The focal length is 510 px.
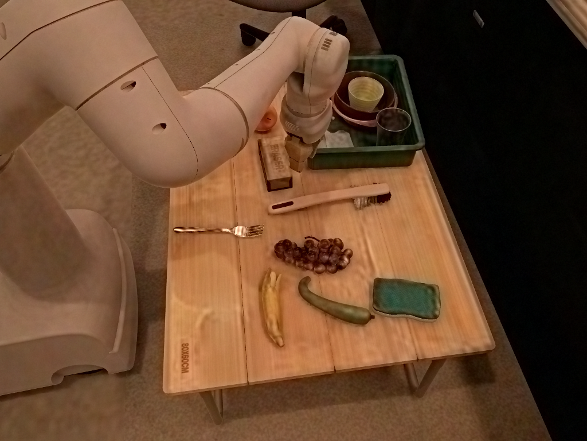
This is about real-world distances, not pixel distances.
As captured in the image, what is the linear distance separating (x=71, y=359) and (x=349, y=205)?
73.0 centimetres

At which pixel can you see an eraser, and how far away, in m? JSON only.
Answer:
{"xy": [281, 169], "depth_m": 1.126}

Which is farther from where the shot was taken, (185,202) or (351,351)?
(185,202)

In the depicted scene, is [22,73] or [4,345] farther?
[4,345]

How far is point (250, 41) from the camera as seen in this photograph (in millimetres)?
2179

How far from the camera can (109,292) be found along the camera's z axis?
1213 mm

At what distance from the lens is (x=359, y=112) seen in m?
1.185

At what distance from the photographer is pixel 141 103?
1.651 feet

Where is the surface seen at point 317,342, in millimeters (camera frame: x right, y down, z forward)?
(43, 220, 929)

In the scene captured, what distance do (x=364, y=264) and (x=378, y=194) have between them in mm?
165

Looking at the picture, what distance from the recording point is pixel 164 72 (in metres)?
0.532

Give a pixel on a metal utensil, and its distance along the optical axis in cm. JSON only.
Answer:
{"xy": [238, 231], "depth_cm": 107.3}

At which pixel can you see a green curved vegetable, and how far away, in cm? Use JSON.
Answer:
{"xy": [359, 316], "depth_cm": 92.7}

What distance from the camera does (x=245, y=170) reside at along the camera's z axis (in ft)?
3.872

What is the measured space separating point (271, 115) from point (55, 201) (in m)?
0.510

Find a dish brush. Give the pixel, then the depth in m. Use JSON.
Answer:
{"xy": [359, 193], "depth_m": 1.094}

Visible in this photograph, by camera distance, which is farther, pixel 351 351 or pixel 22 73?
pixel 351 351

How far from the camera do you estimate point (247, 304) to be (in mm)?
976

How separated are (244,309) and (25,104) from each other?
1.827 feet

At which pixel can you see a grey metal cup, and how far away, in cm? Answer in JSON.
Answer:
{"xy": [389, 119], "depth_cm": 118.1}

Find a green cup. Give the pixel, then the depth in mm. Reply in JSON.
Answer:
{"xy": [358, 91], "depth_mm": 1264}

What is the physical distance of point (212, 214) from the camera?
1.106 meters

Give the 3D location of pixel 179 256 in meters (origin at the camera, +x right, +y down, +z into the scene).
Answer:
(-0.231, 0.073, 1.042)
